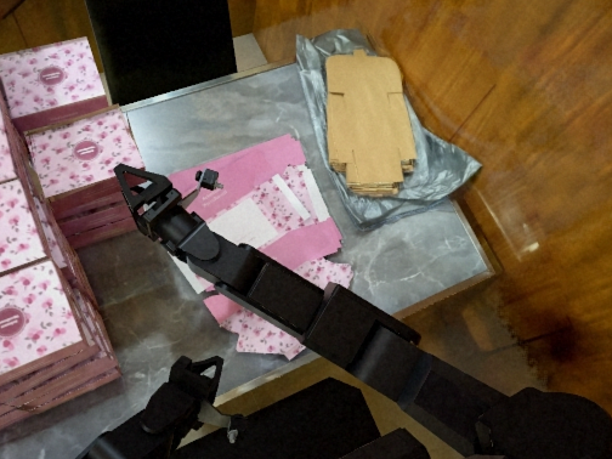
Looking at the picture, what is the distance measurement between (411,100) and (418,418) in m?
0.825

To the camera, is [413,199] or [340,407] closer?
[413,199]

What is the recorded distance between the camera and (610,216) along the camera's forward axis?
99.2 centimetres

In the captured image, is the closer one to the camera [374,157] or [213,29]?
[374,157]

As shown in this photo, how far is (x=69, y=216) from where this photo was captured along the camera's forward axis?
1045mm

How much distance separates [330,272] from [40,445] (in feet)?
1.909

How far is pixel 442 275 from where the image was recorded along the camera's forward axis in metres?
1.271

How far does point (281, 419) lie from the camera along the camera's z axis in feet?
5.229

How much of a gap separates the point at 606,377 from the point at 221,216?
797mm

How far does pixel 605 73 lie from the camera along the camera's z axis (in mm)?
885

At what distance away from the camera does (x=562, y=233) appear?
43.92 inches

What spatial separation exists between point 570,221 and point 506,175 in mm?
164

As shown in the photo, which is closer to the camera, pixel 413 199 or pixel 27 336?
pixel 27 336

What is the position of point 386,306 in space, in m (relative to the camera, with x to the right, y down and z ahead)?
(0.161, 0.152, 1.232)

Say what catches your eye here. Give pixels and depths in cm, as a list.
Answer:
- black chair [182, 34]: 142.6 cm
- pink floral box [98, 361]: 93.2 cm
- grey plastic bag [430, 170]: 131.4 cm

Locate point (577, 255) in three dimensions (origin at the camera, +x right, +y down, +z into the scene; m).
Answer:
(0.491, 0.047, 1.103)

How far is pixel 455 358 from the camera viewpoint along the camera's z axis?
174.2cm

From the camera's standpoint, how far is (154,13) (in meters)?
1.354
